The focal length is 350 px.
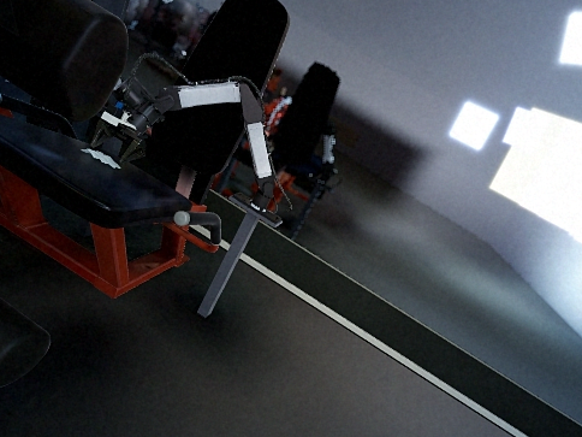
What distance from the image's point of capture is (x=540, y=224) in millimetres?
1598

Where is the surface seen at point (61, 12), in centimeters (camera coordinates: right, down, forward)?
(-26.2, -23.8, 44.9)

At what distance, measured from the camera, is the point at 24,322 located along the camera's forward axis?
0.712 m

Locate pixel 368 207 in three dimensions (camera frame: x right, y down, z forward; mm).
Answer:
(427, -55, 1837)

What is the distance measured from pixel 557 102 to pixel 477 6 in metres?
0.553

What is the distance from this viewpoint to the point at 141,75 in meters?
2.097

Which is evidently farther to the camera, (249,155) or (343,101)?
(249,155)

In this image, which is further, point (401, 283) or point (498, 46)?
point (401, 283)

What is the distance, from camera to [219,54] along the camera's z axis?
128.0cm

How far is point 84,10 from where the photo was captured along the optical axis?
17.72 inches

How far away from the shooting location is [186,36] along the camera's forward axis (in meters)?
1.974

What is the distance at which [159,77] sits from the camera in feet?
6.778

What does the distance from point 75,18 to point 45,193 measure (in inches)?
17.81

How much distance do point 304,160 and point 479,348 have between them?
1393 millimetres

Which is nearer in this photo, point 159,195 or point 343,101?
point 159,195

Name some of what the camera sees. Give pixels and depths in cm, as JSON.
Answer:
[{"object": "black handle", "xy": [61, 124], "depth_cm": 119.2}]

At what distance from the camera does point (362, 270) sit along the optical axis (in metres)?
1.907

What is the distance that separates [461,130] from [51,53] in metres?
1.640
